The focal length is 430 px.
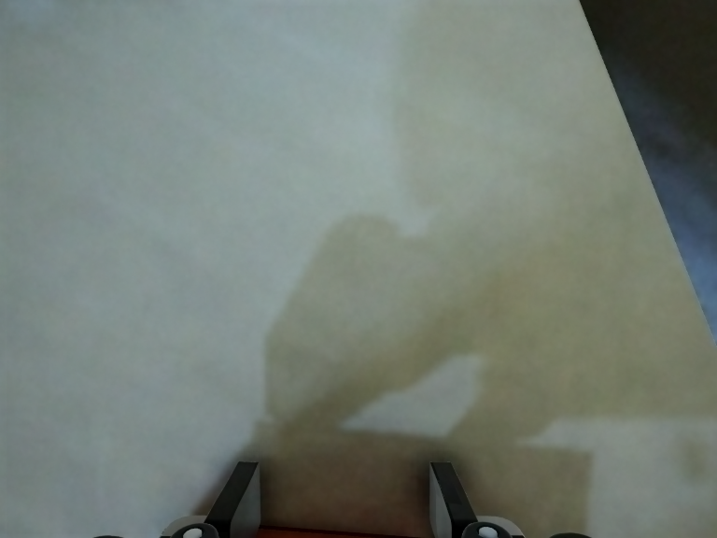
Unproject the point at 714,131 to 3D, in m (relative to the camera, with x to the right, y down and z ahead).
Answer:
(0.289, -0.112, 0.349)

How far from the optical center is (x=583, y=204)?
0.510 feet

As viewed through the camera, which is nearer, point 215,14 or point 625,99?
point 215,14

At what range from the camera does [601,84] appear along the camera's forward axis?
155mm

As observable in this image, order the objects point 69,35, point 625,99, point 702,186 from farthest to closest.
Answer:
point 625,99
point 702,186
point 69,35

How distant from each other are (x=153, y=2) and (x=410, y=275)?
135 millimetres

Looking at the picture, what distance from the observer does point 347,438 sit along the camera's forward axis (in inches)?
6.14

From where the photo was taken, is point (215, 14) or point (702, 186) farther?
point (702, 186)

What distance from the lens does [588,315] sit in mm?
156

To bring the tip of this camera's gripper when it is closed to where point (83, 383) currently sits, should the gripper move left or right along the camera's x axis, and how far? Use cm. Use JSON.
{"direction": "left", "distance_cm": 9.5}

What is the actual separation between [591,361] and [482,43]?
0.12 m

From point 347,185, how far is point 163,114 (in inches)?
2.79

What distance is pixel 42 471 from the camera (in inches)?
6.13

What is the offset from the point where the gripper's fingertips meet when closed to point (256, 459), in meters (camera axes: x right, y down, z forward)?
(-0.032, -0.009, 0.001)

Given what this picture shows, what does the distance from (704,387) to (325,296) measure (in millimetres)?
141

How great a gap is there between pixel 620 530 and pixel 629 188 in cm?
12.4

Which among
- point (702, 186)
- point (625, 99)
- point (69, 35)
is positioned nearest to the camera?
point (69, 35)

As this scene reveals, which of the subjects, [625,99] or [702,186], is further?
[625,99]

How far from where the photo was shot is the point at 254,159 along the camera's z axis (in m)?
0.15

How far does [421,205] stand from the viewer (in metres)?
0.15

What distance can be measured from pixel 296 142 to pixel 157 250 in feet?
0.21

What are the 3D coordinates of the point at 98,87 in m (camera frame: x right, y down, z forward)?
(-0.094, -0.065, 0.155)

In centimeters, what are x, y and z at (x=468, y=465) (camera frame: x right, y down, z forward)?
(4.0, 7.1, 15.6)

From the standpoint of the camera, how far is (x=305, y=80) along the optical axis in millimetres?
155

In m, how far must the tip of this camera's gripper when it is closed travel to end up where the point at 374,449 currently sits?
0.02

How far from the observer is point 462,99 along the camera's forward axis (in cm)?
15.5
